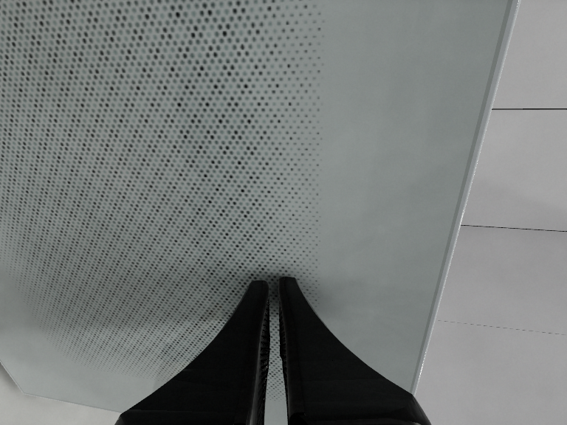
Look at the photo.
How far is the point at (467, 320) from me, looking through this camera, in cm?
around 79.8 centimetres
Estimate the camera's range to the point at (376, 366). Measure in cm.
around 13.4 centimetres
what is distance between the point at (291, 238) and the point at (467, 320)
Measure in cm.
around 86.8 centimetres
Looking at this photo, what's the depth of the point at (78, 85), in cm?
around 9.8 centimetres
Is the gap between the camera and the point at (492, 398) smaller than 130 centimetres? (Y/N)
Y
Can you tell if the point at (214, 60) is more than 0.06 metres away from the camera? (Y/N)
Y
